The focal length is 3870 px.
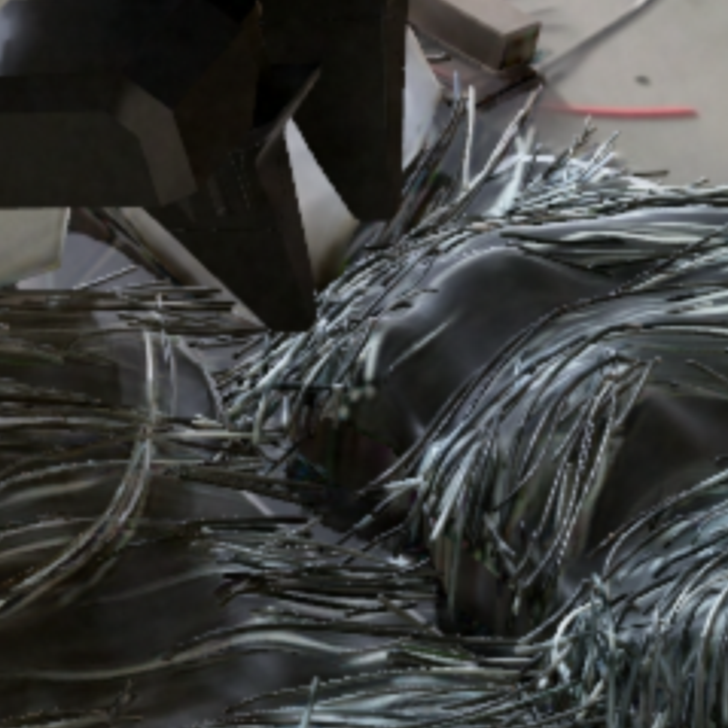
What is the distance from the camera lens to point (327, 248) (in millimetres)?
1185

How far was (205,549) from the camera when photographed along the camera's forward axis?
3.385ft

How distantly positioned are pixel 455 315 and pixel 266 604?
5.33 inches

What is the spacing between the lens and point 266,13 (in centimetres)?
87.3

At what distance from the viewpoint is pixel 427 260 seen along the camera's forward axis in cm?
114.4

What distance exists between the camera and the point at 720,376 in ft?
3.680

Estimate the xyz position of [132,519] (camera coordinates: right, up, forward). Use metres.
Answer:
(-0.062, -0.041, 1.034)

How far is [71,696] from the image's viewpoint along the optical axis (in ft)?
3.219

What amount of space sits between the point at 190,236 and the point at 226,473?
23.7 cm

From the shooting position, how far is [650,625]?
0.996 m

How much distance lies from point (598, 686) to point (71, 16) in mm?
290

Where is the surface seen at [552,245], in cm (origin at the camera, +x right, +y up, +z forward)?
(5.6, 3.5, 115.6)

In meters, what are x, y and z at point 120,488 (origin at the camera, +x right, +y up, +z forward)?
(-0.065, -0.033, 1.040)

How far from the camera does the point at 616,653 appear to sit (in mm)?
1000

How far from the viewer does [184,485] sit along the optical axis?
42.03 inches

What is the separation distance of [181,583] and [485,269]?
0.541 feet
